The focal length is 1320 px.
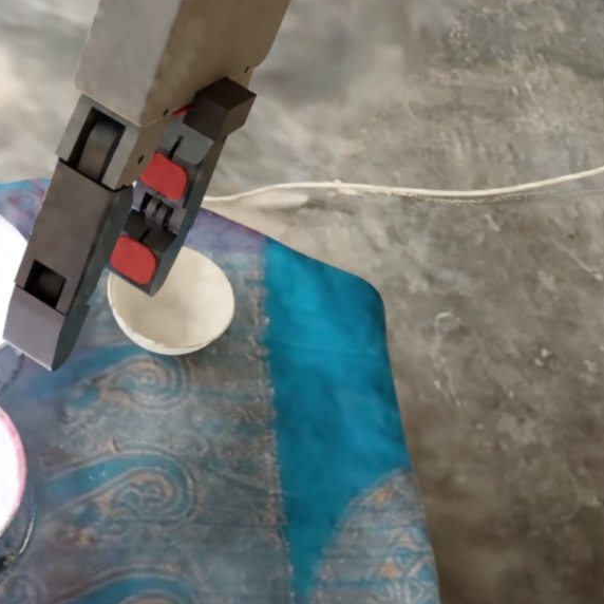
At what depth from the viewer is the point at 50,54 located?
188.0 centimetres

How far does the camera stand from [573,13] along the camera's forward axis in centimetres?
231.0

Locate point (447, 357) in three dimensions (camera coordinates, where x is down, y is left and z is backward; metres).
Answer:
(0.073, -0.192, -1.746)

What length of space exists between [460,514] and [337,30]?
86.2 centimetres

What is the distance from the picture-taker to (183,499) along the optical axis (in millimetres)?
948

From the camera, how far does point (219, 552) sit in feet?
3.055

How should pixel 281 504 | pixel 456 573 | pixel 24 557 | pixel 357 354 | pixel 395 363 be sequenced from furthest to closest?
pixel 395 363, pixel 456 573, pixel 357 354, pixel 281 504, pixel 24 557

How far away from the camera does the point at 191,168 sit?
0.868 m

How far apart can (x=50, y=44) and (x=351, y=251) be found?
52.9 cm

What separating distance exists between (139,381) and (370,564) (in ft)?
0.722

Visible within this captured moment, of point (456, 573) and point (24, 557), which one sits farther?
point (456, 573)

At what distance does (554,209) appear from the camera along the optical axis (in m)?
1.984

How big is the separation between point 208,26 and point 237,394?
36.2cm

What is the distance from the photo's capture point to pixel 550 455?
1.695 meters

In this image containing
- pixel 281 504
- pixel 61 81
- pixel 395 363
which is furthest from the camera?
pixel 61 81

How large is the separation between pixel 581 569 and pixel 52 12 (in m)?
1.082

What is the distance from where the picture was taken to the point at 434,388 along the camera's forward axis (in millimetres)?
1709

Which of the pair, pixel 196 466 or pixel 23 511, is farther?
pixel 196 466

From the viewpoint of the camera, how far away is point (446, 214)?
191.1cm

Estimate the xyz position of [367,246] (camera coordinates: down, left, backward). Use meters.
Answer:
(-0.077, -0.091, -1.828)

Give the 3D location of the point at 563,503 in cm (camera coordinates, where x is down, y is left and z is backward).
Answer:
(25.2, -32.8, -165.4)

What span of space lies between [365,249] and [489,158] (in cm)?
31.0

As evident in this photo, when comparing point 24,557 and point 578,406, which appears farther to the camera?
point 578,406
